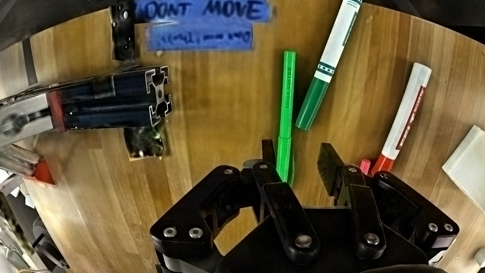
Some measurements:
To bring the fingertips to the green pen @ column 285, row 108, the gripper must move 0.1 inches left, 0.8 inches up and 1.5 inches forward.
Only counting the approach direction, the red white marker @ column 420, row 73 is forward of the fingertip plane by 1.0 inches.
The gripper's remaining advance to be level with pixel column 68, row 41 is 2.5 inches.
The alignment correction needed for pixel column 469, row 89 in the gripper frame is 7.8 inches right and 2.3 inches up.
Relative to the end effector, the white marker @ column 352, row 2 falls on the right.
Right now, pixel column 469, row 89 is 8.3 inches from the gripper tips.
